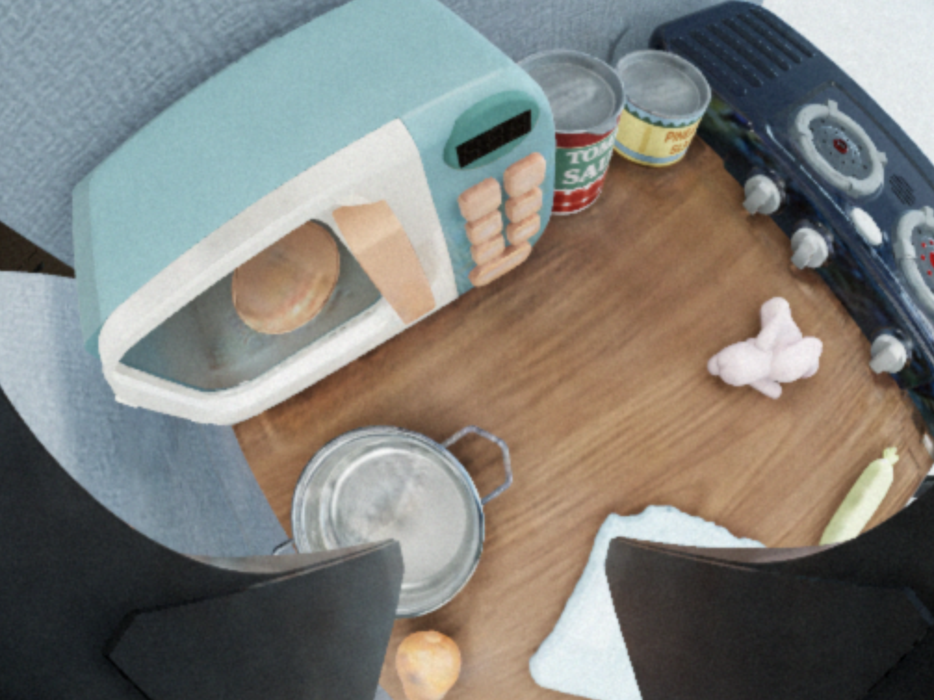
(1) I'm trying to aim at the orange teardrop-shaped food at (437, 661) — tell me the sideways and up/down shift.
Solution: 30 millimeters left, then 132 millimeters down
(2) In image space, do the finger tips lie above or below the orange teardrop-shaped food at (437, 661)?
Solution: above
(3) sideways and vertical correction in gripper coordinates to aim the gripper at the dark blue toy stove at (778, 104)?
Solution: 208 millimeters right, then 143 millimeters up
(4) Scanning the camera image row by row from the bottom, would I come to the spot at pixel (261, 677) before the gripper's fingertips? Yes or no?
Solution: yes
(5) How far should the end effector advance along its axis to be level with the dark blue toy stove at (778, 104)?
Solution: approximately 229 millimeters
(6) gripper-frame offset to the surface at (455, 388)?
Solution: 24 millimeters left, then 37 millimeters down, then 154 millimeters forward
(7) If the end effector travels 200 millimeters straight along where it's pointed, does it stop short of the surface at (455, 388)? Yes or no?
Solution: no
